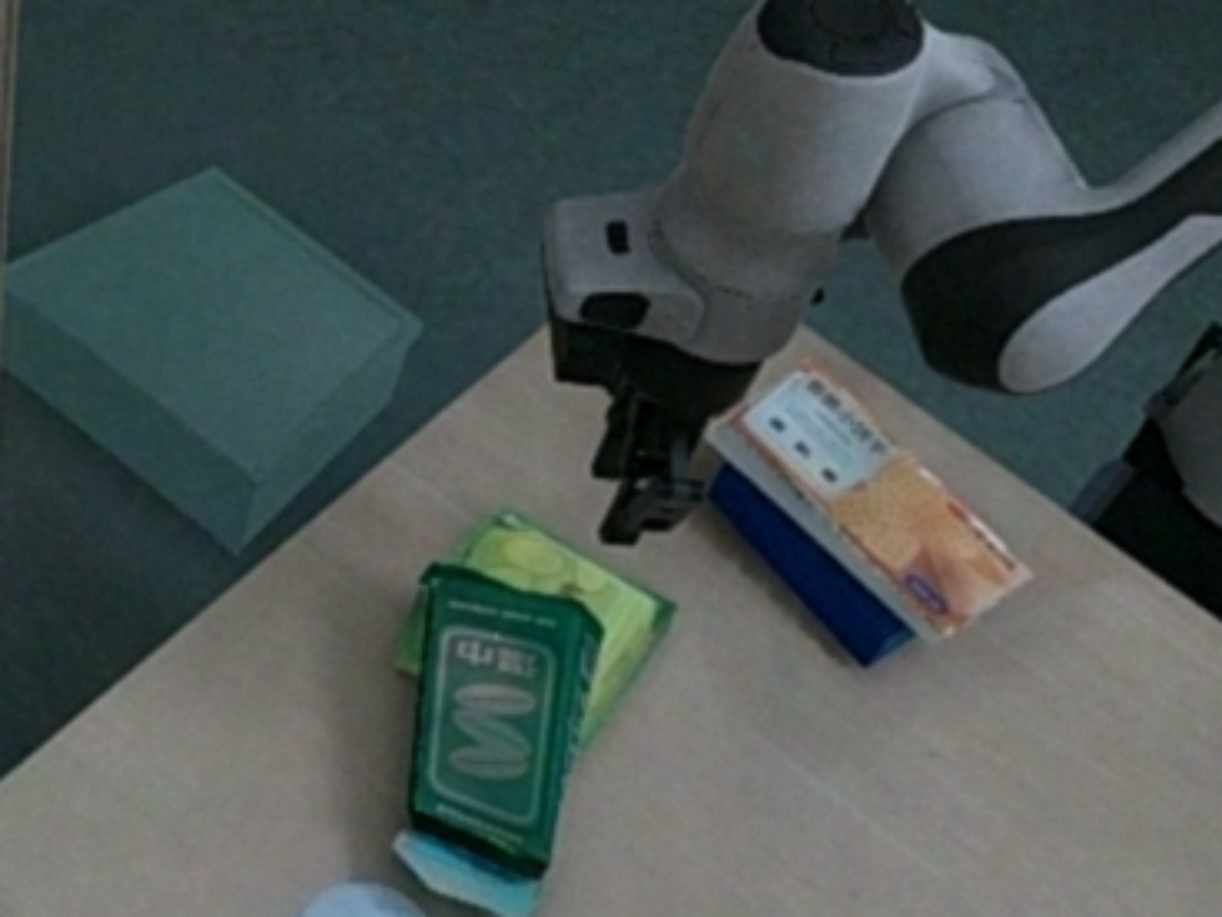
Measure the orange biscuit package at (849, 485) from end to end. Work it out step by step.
Actual size ≈ 20.2 cm
Opposite edges: (757, 395), (979, 614)
Size in pixels = sqrt((979 - 757)^2 + (614 - 395)^2) = 312 px
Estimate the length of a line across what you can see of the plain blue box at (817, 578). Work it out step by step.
Actual size ≈ 16.1 cm
Opposite edges: (717, 478), (889, 650)
Size in pixels = sqrt((889 - 717)^2 + (650 - 478)^2) = 243 px
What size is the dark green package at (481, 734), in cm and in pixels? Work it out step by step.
Actual size ≈ 17.7 cm
Opposite edges: (444, 893), (516, 588)
Size in pixels = sqrt((516 - 444)^2 + (893 - 588)^2) = 313 px
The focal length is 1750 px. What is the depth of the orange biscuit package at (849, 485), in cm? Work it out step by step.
Depth = focal length * actual size / size in pixels = 1750 * 20.2 / 312 = 113.3 cm
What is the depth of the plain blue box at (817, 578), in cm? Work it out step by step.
Depth = focal length * actual size / size in pixels = 1750 * 16.1 / 243 = 115.9 cm
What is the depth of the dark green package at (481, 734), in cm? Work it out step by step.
Depth = focal length * actual size / size in pixels = 1750 * 17.7 / 313 = 99.0 cm
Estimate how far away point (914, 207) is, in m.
0.779
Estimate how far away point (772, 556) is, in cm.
115.1
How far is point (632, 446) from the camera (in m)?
0.916
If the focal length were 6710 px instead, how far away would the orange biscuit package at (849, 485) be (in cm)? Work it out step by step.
Depth = focal length * actual size / size in pixels = 6710 * 20.2 / 312 = 434.4 cm
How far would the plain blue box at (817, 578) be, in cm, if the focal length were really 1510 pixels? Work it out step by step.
Depth = focal length * actual size / size in pixels = 1510 * 16.1 / 243 = 100.0 cm
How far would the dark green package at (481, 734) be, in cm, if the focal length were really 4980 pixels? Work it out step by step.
Depth = focal length * actual size / size in pixels = 4980 * 17.7 / 313 = 281.6 cm
